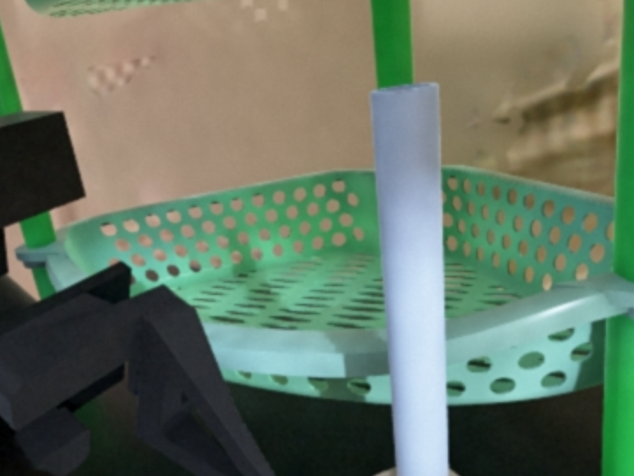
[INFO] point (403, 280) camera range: 18.4 cm
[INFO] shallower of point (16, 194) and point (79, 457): point (16, 194)
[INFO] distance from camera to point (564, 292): 23.8 cm
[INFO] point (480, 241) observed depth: 44.6 cm
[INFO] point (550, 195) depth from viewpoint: 37.1 cm
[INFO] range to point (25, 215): 15.5 cm
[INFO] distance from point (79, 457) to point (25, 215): 11.2 cm
